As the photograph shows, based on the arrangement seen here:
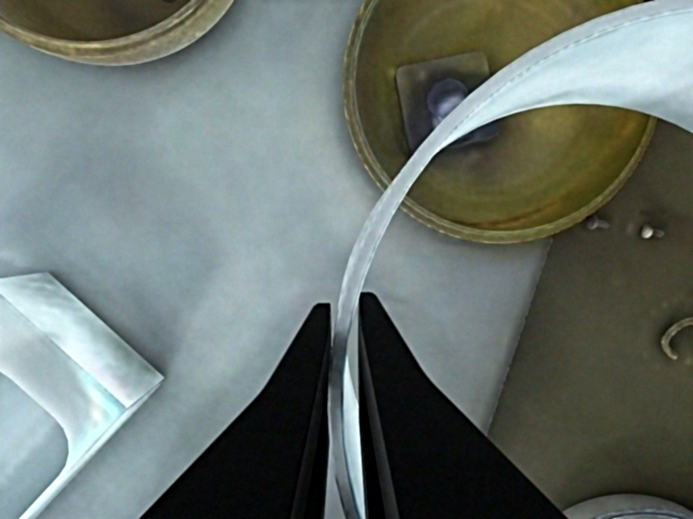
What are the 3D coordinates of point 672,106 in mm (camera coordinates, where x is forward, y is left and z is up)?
(139, -89, 42)

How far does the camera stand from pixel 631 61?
112 millimetres

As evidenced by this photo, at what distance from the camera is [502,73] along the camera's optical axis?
0.09 m

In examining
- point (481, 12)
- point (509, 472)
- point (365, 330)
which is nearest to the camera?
point (509, 472)

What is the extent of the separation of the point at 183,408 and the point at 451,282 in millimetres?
152

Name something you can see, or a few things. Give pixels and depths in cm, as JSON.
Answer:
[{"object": "small curvy wire", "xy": [674, 329], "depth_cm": 25.4}]

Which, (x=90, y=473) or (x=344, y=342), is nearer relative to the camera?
(x=344, y=342)

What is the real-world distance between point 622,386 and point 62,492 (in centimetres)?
29.7

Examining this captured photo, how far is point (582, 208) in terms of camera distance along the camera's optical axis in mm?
225

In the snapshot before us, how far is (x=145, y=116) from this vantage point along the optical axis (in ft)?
0.83

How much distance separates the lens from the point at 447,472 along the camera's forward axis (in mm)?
50

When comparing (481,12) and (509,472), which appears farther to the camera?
(481,12)

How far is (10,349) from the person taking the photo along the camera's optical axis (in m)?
0.21

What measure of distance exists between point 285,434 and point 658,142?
0.881 ft

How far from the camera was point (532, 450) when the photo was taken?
266 mm

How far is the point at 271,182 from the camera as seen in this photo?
0.25 m

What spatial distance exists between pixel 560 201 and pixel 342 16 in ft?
0.46

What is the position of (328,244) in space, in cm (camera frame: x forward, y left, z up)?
(25.5, 0.9, 0.8)
